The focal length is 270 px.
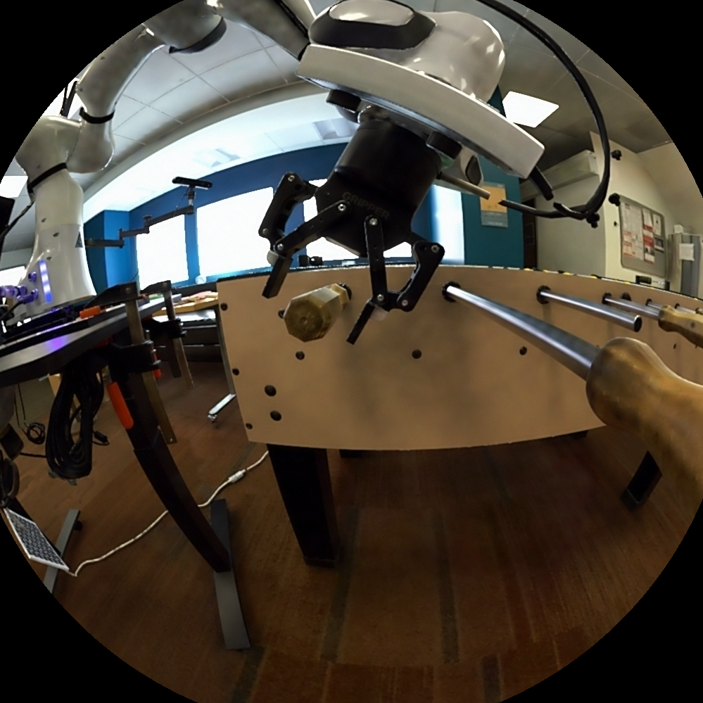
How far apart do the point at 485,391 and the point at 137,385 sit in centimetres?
51.7

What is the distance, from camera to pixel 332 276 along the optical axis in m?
0.343

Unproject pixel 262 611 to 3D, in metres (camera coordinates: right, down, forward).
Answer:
(-0.253, 0.754, 0.474)

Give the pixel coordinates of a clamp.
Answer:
(161, 333)

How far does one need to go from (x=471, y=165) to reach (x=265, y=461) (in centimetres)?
132.2

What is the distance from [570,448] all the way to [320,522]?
1.287 meters

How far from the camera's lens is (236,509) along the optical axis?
86.6 centimetres

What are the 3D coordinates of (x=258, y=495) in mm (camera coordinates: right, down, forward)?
(-386, 605, 952)

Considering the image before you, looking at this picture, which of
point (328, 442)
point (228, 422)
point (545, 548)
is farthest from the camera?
point (228, 422)

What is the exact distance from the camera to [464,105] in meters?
0.077

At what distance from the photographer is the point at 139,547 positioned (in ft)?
1.900

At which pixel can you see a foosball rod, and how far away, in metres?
[622, 380], 0.052 metres

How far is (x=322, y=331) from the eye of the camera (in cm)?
19.0

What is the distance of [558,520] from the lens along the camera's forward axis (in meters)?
0.641

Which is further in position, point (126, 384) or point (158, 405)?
point (126, 384)

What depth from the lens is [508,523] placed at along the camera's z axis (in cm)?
70.7

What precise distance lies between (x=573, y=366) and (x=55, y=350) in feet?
1.106

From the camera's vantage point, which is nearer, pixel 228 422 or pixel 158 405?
pixel 158 405

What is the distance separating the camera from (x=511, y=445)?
1.126 m
